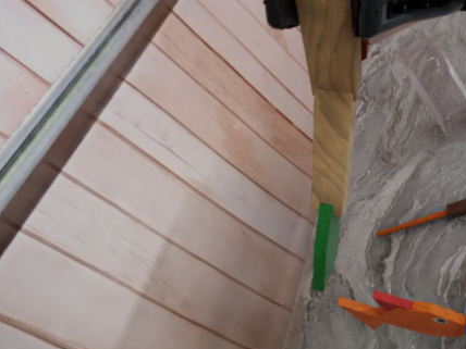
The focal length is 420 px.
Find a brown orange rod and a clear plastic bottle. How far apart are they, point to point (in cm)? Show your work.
Brown orange rod: pixel (454, 210), depth ≈ 45.1 cm
Clear plastic bottle: pixel (418, 54), depth ≈ 45.2 cm
Offset in the image plane ≈ 17.2 cm
Depth offset = 45.2 − 45.1 = 0.1 cm
Distance = √(offset in the image plane² + depth offset²) = √(17.2² + 0.1²) = 17.2 cm
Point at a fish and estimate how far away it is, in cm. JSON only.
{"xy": [400, 311], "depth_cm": 33.4}
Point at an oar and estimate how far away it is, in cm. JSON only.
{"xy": [334, 40], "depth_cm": 11.1}
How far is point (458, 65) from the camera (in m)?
0.605
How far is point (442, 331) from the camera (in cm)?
33.9
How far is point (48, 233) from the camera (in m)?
0.409
